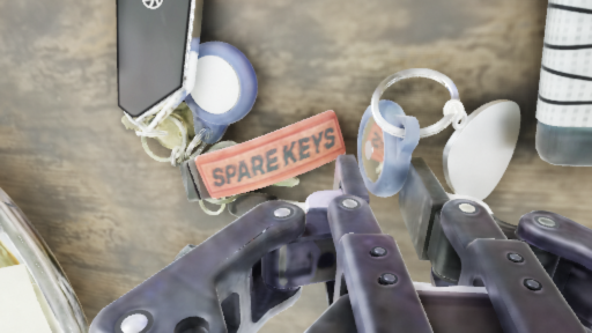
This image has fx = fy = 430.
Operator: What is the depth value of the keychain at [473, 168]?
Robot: about 15.9 centimetres
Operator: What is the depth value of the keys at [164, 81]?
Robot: about 18.8 centimetres
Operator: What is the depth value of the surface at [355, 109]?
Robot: about 18.6 centimetres
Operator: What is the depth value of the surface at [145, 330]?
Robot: about 7.3 centimetres
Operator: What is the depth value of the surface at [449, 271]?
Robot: about 12.2 centimetres
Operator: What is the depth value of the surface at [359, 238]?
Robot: about 9.4 centimetres
